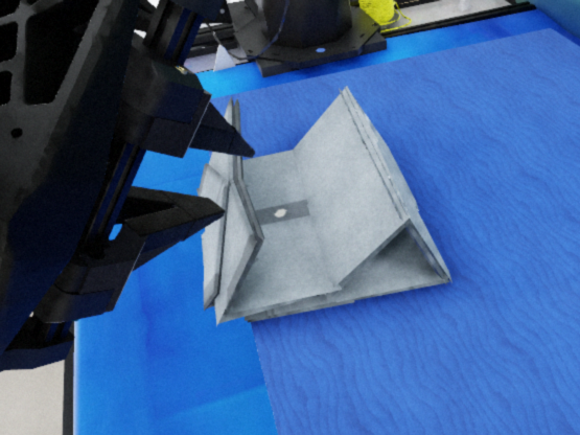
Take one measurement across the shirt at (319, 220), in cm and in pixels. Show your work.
True span: about 15.8 cm
Edge pixels: (203, 275), (405, 180)
Apparent span = sqrt((405 - 203)^2 + (275 - 180)^2) = 223 px
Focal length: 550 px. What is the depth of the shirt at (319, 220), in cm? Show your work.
Depth = focal length * true span / apparent span = 550 * 15.8 / 223 = 39.0 cm
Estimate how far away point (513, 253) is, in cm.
39.9
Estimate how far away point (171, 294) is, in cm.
49.2
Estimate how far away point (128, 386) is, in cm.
42.5
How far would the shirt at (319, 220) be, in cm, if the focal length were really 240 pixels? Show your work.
Depth = focal length * true span / apparent span = 240 * 15.8 / 223 = 17.0 cm
